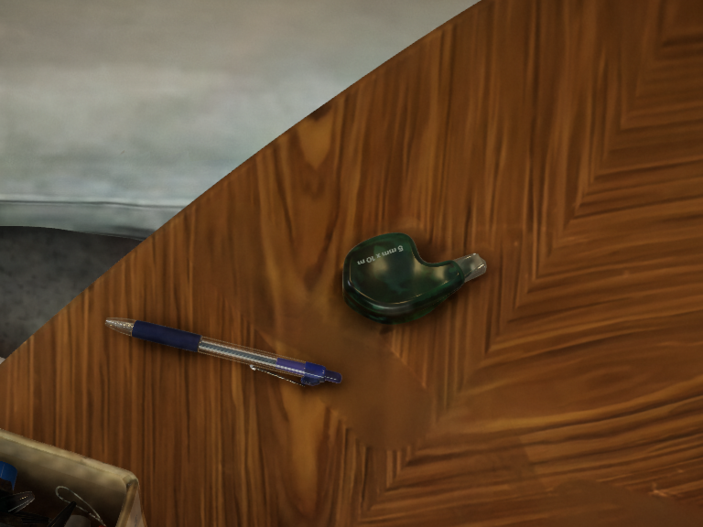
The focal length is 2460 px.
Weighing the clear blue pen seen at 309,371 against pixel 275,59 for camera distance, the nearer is the clear blue pen seen at 309,371.
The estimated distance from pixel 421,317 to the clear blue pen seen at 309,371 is eight centimetres.
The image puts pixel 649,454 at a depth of one hundred forty-one centimetres.
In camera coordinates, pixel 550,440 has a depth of one hundred forty-one centimetres.
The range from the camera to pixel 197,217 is one hundred forty-six centimetres.
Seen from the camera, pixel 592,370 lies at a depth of one hundred forty-three centimetres.
